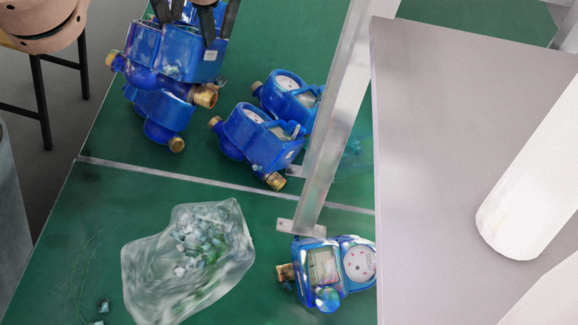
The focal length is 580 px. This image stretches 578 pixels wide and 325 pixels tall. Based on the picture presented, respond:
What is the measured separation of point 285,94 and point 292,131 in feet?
0.312

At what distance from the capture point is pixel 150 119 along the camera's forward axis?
111.8 cm

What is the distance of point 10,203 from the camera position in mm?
1104

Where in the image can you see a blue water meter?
(314, 262)

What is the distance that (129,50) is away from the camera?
890 millimetres

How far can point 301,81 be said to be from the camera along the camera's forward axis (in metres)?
1.228

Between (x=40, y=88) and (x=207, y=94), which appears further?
(x=40, y=88)

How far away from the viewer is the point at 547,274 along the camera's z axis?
292 mm

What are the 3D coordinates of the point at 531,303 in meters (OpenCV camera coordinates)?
(0.122, 0.071, 0.291)

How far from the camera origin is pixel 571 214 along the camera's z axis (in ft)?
1.511

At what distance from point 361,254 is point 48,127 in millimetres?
1444

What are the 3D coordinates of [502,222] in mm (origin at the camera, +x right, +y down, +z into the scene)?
(179, 50, 483)

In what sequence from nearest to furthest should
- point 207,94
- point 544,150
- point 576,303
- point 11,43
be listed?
point 576,303 → point 544,150 → point 207,94 → point 11,43

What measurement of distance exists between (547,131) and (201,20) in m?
0.521

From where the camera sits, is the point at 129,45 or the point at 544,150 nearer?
the point at 544,150

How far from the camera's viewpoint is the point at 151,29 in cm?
87.1

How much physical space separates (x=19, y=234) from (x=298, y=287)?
614 millimetres

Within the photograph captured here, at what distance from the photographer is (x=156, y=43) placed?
0.864 meters

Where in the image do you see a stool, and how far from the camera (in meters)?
(7, 44), 1.745 meters
